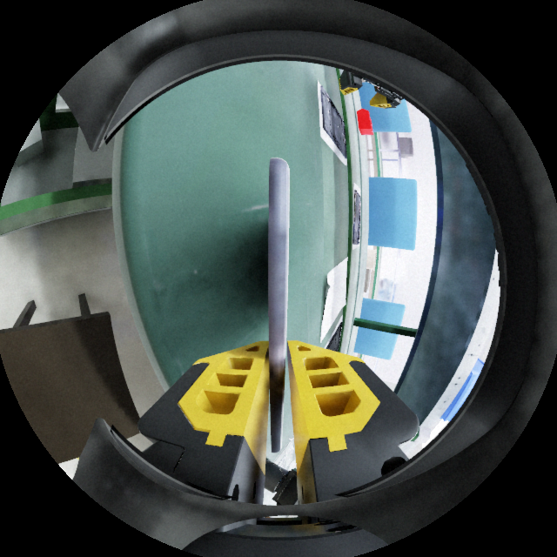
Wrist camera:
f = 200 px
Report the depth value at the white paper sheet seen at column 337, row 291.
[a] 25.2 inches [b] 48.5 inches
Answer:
a
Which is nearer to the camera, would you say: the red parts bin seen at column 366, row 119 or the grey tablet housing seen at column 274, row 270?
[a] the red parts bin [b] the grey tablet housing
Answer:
b
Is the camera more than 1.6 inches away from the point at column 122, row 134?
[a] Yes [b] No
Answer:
a
